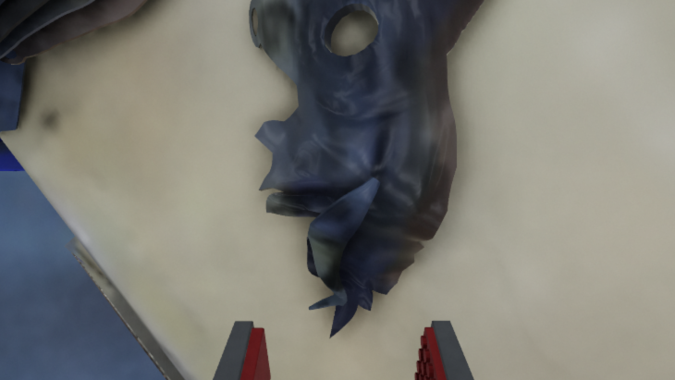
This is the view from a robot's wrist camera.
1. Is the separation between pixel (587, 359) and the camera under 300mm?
yes
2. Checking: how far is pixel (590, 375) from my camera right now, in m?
0.176m
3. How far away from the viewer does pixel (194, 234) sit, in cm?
21.1cm
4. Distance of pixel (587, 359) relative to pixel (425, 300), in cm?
7.3cm
